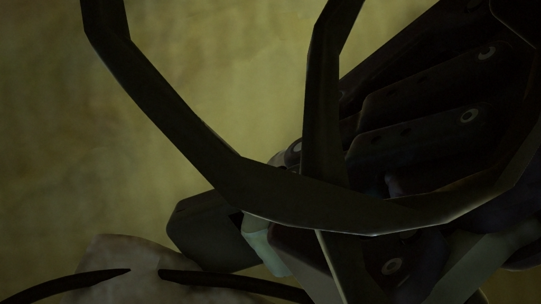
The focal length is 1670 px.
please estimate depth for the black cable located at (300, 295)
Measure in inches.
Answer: Approximately 17.5 inches.
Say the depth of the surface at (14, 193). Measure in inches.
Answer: Depth: 21.3 inches.
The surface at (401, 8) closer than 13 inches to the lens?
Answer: No.
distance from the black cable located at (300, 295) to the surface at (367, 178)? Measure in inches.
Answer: Straight line: 2.0 inches.
